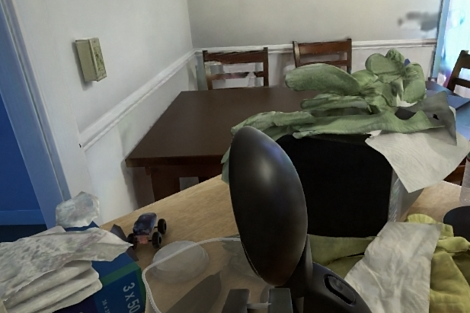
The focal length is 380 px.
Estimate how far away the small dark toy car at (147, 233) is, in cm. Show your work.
Actual size ≈ 5.2 cm
Edges: (134, 226), (161, 240)
Apparent size = √((161 − 134)² + (240 − 226)²) = 30 px
Depth = focal length × actual size / apparent size = 380 × 5.2 / 30 = 65.9 cm
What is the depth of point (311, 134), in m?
0.535
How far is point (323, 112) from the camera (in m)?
0.591
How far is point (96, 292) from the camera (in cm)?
45.8
